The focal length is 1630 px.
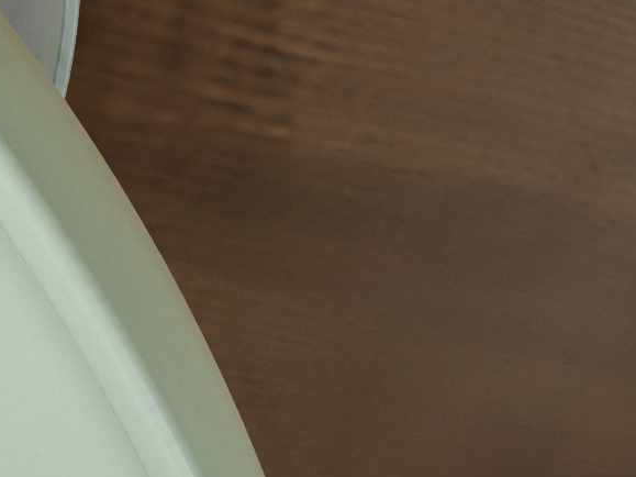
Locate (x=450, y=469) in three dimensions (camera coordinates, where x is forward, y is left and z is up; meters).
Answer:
(0.328, -0.026, -0.046)

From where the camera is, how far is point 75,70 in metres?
0.286

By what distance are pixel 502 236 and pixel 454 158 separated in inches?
0.75

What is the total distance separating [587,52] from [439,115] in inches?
1.23

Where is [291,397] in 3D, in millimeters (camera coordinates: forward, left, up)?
(314, 5, -30)

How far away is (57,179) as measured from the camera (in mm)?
70

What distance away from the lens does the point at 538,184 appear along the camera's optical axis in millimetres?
316

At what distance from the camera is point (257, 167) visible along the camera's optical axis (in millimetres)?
300

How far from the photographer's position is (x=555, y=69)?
1.018 ft

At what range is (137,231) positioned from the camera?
81mm

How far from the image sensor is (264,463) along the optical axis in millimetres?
316

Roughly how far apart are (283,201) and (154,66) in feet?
0.117

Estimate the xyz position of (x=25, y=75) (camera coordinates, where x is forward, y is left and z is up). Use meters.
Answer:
(0.076, 0.014, 0.008)

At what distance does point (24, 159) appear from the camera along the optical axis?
68mm

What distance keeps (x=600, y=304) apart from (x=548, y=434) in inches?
1.11

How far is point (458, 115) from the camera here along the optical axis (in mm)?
308
